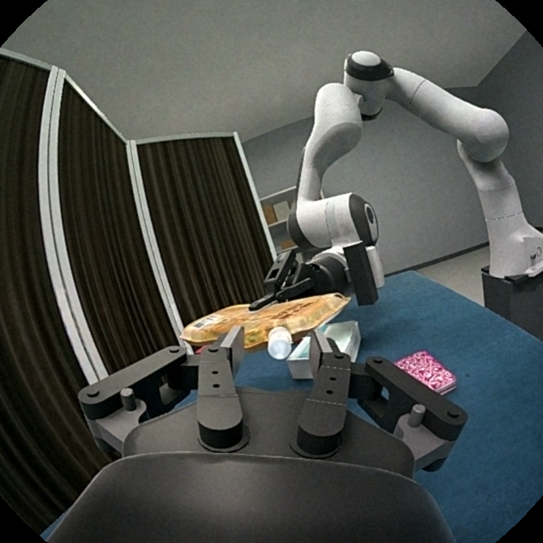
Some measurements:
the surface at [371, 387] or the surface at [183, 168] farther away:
the surface at [183, 168]
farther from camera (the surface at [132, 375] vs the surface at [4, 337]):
the surface at [4, 337]
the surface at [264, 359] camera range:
49.9 cm
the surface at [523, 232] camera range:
33.5 cm
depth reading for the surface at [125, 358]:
57.0 cm
